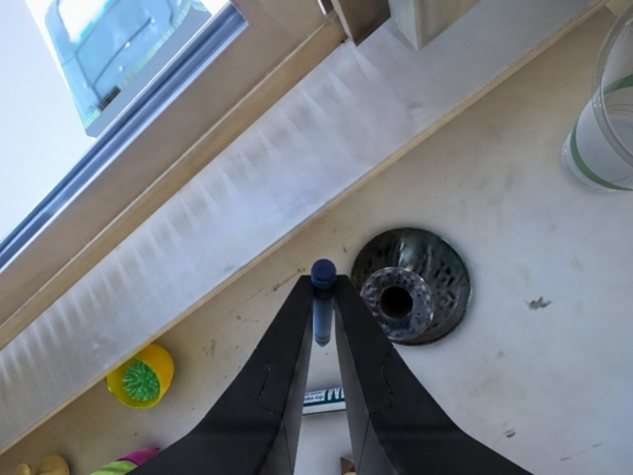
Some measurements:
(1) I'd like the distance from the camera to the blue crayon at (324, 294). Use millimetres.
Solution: About 107 mm from the camera.
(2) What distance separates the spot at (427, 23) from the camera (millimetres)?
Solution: 177 mm, roughly.
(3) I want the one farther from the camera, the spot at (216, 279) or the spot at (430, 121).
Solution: That would be the spot at (216, 279).
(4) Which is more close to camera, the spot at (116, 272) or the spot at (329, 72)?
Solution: The spot at (329, 72) is nearer.
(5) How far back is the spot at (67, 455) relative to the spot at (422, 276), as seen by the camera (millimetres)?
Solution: The spot at (67, 455) sits 151 mm further back.
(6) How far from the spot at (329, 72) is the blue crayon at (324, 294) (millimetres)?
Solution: 167 mm
